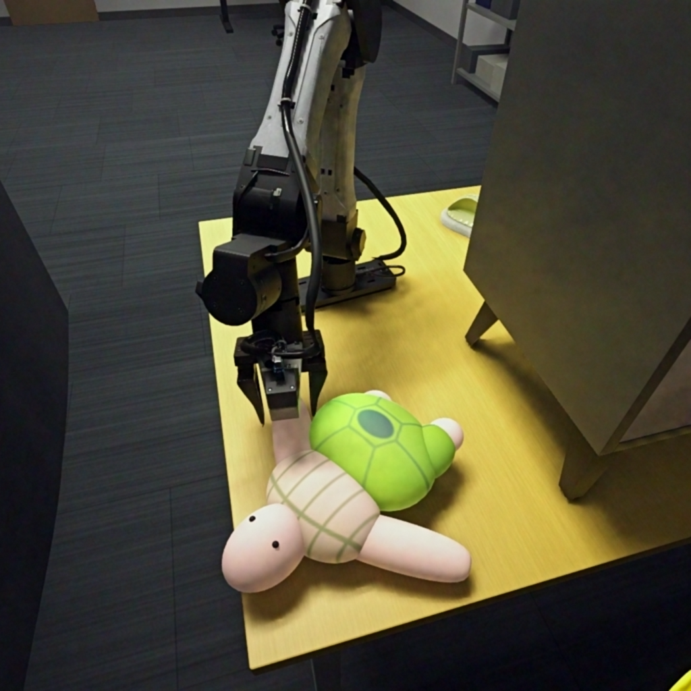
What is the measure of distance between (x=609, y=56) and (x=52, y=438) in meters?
1.561

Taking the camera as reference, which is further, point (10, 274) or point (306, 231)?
point (10, 274)

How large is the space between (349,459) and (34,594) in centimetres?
108.4

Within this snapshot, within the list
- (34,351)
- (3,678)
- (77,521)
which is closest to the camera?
(3,678)

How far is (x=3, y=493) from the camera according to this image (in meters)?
1.073

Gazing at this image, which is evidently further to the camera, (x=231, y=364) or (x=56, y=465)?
(x=56, y=465)

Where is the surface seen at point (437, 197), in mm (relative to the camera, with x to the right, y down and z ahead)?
(201, -323, 1082)

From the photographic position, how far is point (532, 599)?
120.3 cm

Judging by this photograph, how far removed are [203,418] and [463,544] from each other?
46.98 inches

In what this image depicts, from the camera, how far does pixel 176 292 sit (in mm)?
2030

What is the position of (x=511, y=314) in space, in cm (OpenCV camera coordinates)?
(19.7, -3.6, 58.9)

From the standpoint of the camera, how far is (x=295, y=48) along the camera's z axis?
0.490m

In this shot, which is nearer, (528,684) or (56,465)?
(528,684)

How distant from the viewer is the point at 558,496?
22.87 inches

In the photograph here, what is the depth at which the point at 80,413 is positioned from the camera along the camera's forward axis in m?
1.591

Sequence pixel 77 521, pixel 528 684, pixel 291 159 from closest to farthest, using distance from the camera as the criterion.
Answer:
pixel 291 159 < pixel 528 684 < pixel 77 521

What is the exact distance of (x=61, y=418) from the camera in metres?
1.534

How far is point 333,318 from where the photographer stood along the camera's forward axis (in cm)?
79.9

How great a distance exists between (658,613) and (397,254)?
1.088 metres

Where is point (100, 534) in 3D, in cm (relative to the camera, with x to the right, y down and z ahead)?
(-64.7, 49.9, 131.1)

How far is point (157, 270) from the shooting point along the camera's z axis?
2137 mm

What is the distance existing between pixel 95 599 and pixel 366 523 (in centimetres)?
104.0

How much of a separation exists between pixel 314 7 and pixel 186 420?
1.308m
